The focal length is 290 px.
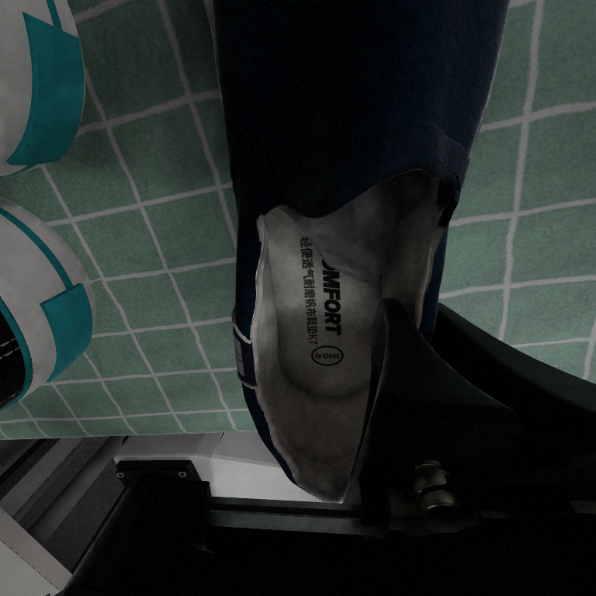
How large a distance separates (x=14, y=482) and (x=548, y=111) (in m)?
1.450

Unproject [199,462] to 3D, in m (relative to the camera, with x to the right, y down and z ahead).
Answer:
(-0.096, 0.159, 0.280)

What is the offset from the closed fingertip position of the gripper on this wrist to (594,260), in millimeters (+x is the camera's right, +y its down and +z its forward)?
(105, -26, 23)

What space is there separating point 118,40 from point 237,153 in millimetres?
96

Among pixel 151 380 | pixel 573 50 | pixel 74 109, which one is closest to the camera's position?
pixel 74 109

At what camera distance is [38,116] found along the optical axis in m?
0.061

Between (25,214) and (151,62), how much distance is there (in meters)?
0.094

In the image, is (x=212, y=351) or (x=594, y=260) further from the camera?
(x=212, y=351)

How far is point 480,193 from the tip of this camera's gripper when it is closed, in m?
0.073

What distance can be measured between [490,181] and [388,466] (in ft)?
0.453

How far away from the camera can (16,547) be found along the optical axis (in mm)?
463

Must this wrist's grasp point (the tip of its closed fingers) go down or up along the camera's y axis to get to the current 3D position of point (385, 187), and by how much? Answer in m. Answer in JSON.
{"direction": "up", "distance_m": 0.042}

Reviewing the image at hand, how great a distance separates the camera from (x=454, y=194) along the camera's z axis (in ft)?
0.216

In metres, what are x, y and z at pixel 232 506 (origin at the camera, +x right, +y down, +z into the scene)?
(-0.013, 0.041, 0.056)

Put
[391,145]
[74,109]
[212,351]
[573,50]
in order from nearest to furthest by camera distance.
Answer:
[391,145]
[74,109]
[573,50]
[212,351]

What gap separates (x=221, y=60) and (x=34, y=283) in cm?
8.3

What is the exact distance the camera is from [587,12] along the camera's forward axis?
0.106 metres

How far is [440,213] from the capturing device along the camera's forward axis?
0.079 metres

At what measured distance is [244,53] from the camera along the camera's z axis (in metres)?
0.078

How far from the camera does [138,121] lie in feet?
0.464

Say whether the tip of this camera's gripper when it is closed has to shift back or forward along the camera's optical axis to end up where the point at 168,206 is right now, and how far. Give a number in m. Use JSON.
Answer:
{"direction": "forward", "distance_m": 0.037}

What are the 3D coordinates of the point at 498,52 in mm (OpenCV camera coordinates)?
(43, -53, 62)

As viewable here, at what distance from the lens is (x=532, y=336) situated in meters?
0.167

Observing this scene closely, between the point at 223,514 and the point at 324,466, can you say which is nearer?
the point at 223,514

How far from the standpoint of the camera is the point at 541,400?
6.1 cm

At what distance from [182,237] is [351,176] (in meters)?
0.140

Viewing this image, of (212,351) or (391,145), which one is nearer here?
(391,145)
